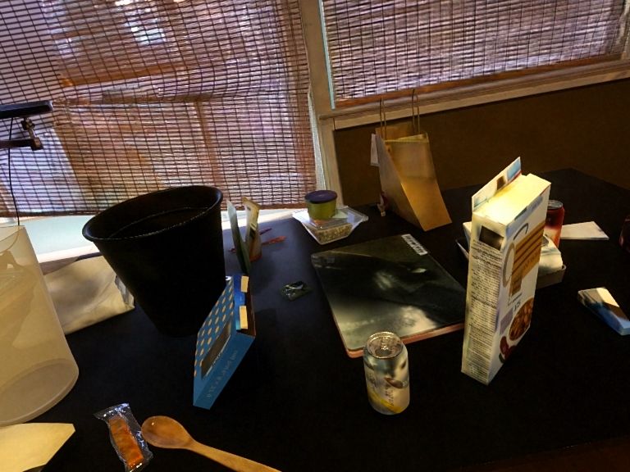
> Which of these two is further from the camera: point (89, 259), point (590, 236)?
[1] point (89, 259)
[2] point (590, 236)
[1] point (89, 259)
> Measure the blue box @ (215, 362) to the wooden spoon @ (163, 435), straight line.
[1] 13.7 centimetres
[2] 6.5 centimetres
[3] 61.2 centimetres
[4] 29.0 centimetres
[1] 13.7 centimetres
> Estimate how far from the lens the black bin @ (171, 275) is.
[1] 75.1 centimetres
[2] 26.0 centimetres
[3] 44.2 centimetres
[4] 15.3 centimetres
[1] 75.1 centimetres
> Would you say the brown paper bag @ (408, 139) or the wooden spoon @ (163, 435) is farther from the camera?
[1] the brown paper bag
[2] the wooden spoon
[1] the brown paper bag
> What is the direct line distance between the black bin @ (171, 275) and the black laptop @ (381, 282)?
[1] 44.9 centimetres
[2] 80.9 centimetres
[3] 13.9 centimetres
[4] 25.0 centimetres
[1] 44.9 centimetres
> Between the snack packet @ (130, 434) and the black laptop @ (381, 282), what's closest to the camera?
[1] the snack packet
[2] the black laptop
[1] the snack packet
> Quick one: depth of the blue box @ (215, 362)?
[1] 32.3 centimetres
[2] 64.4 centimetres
[2] 64.4 centimetres
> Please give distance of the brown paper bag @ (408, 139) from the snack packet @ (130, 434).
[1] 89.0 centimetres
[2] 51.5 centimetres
[1] 89.0 centimetres
